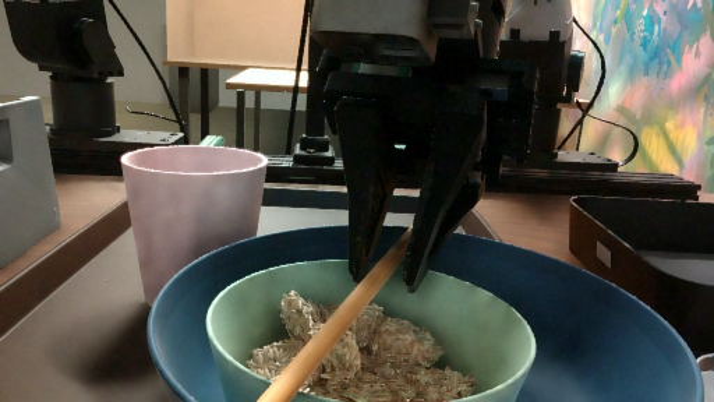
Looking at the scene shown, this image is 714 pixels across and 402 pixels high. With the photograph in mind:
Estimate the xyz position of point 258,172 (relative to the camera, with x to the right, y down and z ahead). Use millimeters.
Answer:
(-52, -15, 299)

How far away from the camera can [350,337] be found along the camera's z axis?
0.23m

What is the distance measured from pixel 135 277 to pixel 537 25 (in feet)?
1.48

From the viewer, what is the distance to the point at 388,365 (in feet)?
0.81

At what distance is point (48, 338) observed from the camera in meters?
0.28

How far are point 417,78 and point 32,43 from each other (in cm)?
47.3

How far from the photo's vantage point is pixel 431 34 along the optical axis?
0.21 meters

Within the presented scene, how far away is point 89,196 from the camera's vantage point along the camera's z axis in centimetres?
53.8

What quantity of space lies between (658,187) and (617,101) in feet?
3.86

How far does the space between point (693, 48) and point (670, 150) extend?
0.814 ft

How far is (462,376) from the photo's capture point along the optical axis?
23.7 cm

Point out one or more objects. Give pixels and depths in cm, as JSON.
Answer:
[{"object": "wooden chopstick", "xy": [313, 351], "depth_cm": 16.8}]

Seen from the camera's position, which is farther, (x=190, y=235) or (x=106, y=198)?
(x=106, y=198)

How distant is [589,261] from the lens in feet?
1.39

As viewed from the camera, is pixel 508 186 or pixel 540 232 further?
pixel 508 186

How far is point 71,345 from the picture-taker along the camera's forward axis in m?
0.28

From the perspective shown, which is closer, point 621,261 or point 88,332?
point 88,332

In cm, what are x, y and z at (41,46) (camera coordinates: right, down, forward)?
(-30.8, -15.0, 55.7)
